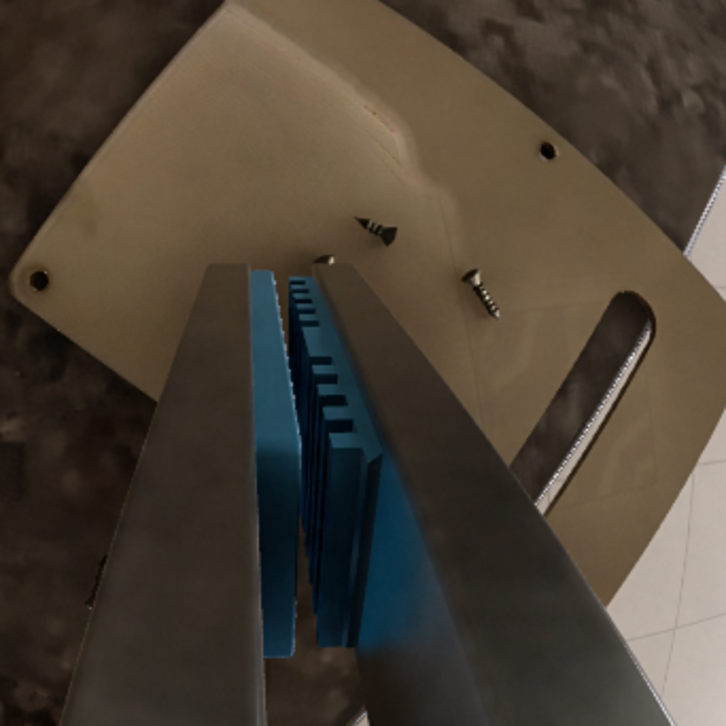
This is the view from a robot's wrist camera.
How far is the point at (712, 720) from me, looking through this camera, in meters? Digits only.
1.054

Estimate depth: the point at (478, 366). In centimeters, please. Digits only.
11.3

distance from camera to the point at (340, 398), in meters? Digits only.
0.048

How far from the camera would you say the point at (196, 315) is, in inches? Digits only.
2.3

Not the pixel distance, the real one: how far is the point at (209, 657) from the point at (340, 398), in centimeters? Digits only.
2.8

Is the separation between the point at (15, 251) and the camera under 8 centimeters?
No.

